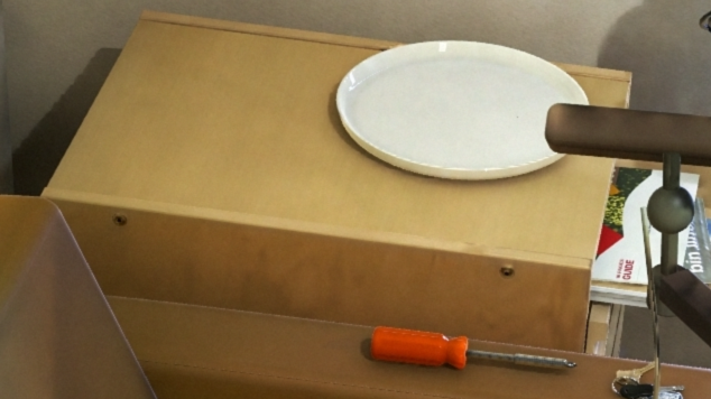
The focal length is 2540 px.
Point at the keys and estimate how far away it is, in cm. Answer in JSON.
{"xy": [633, 383], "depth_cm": 235.3}
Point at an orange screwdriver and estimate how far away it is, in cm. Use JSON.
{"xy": [414, 344], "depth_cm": 234.5}
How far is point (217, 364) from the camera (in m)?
2.346
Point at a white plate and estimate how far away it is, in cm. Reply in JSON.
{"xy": [458, 104], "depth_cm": 267.3}
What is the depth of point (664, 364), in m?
2.388
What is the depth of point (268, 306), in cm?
251.7
